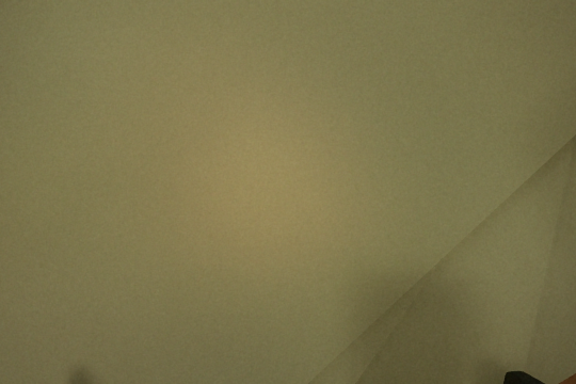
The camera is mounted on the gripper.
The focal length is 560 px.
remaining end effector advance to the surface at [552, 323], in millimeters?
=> 39 millimeters
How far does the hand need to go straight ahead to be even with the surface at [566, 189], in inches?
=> 2.4 inches
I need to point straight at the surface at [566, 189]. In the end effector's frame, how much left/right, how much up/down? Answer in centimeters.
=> Right: 9.2 centimeters, then up: 1.6 centimeters
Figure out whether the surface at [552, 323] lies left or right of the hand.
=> Right
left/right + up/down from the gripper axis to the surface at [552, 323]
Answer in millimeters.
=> Right: 83 millimeters, then down: 13 millimeters
